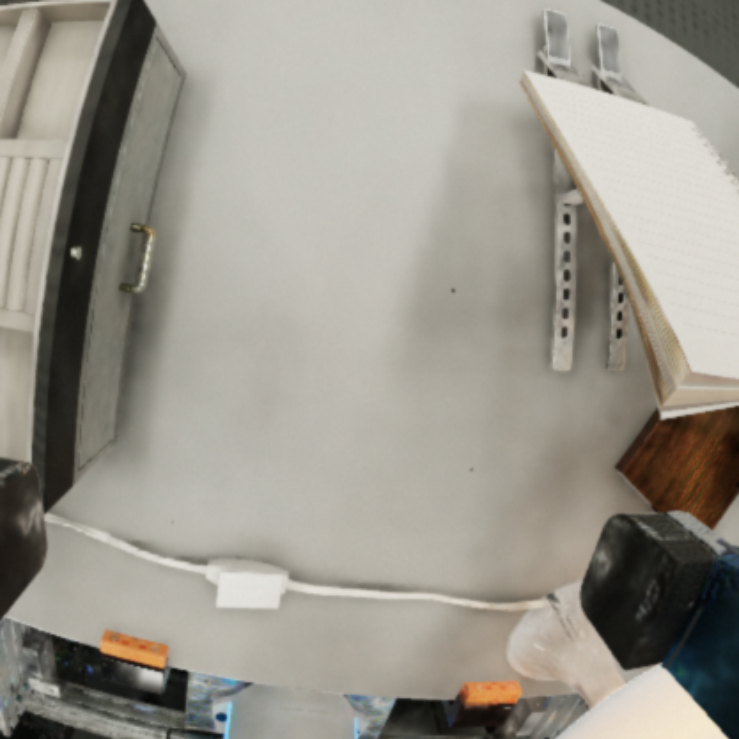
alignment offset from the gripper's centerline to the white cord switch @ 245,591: 0.046 meters to the left, 0.174 meters down.
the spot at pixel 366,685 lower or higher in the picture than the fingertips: Lower.
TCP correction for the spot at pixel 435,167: 0.076 meters to the right, 0.103 meters up.
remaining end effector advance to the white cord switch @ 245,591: 0.214 meters.
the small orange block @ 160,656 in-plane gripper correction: 0.122 meters to the left, 0.255 meters down.
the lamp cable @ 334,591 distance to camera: 0.329 meters.
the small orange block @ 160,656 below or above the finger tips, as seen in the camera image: Below.
